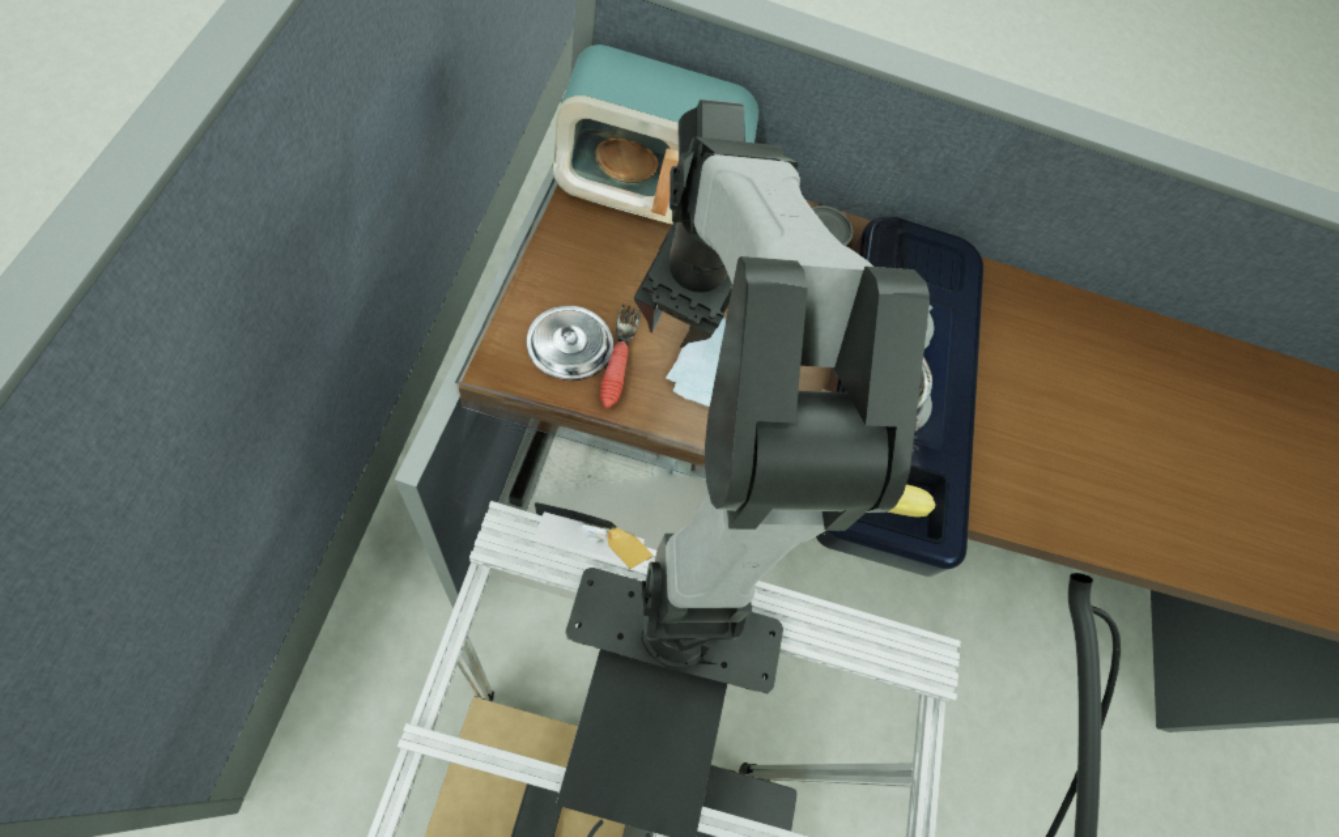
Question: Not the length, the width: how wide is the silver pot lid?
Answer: Roughly 9.6 cm.

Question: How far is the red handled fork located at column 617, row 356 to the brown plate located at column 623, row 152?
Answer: Roughly 28.4 cm.

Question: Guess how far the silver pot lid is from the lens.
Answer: Roughly 85.0 cm.

